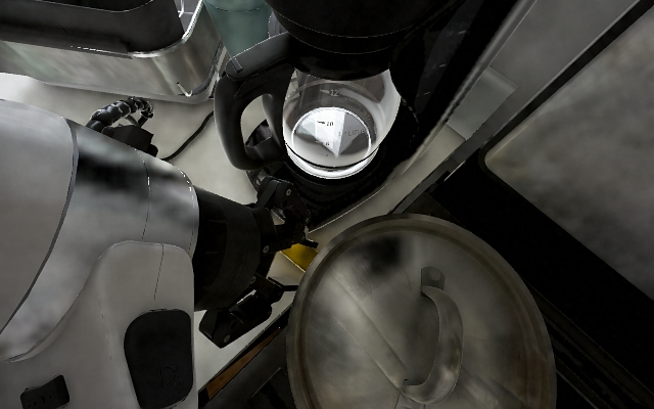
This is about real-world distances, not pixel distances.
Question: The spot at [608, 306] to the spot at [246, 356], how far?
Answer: 118.7 cm

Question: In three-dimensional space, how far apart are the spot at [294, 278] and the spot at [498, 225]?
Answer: 26.3 cm

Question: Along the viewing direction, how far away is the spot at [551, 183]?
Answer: 20.6 cm

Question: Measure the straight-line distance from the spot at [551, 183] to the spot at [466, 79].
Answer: 11.2 cm

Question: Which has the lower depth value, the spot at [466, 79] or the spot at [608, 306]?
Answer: the spot at [466, 79]

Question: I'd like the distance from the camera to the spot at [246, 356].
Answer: 108.8 cm

